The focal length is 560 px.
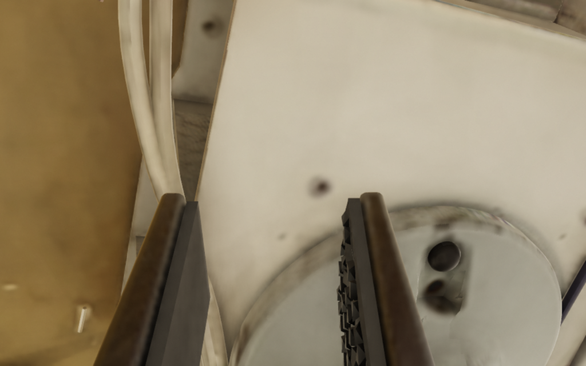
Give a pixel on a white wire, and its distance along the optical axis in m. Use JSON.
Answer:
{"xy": [146, 111], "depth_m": 0.122}

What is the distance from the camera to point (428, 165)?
15.3 centimetres

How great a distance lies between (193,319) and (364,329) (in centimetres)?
3.1

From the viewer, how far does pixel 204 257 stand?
0.102m

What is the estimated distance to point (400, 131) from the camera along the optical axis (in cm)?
14.6

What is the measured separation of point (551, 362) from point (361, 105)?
0.141 metres

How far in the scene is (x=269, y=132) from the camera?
13.7 centimetres

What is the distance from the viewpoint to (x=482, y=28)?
5.42 inches

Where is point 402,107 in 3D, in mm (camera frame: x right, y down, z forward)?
(28, -19, 143)

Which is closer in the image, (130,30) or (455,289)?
(130,30)

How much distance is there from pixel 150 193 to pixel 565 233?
171 millimetres

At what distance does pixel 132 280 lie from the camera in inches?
3.12

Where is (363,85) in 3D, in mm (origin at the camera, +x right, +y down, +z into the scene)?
(17, -24, 137)

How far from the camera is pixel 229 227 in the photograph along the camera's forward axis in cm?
14.7

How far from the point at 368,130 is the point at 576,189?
0.248 feet

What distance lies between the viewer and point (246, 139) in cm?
13.6

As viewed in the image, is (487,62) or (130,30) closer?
(130,30)

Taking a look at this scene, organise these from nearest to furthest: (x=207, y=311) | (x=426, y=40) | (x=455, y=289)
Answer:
(x=207, y=311) → (x=426, y=40) → (x=455, y=289)
